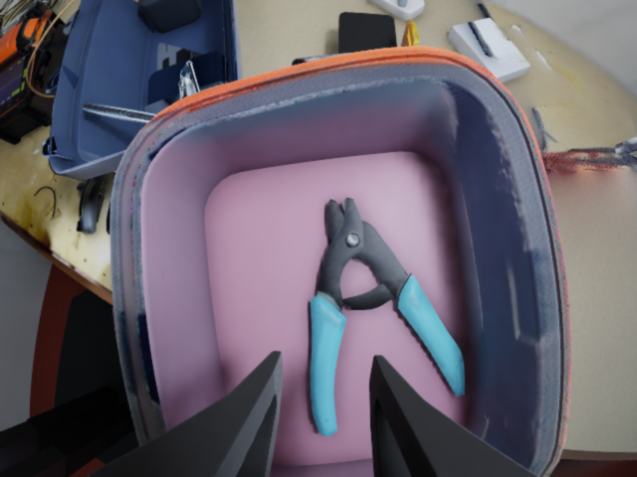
In camera coordinates, the spot at (25, 350) has a depth of 0.97 m.
The spot at (43, 445) and the blue handled wire stripper at (450, 357) are 0.89 m apart.
Straight-line distance, the spot at (153, 24) to the spot at (25, 350): 1.55 m.
The depth of the blue handled wire stripper at (450, 357) is 0.17 m.
In this photo, of the spot at (124, 138) and the spot at (526, 246), the one closer to the camera is the spot at (526, 246).
The real-world distance between the spot at (526, 246) and the spot at (124, 138) is approximately 0.37 m.
The camera is separated from the spot at (414, 2) by 0.32 m.
